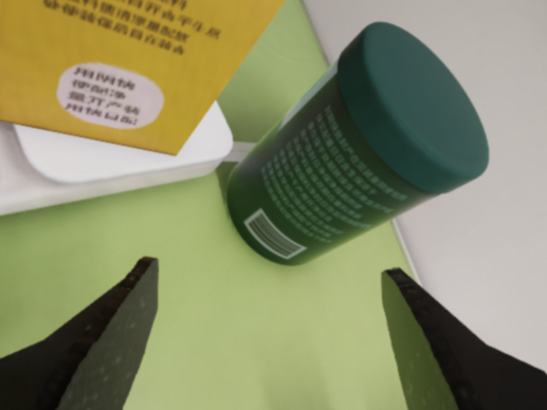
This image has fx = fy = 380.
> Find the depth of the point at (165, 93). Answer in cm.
19.6
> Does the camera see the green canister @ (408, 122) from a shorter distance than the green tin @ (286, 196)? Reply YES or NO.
YES
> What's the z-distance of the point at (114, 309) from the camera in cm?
6.4
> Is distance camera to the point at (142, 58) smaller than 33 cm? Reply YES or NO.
YES
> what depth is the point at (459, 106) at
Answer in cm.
22.8
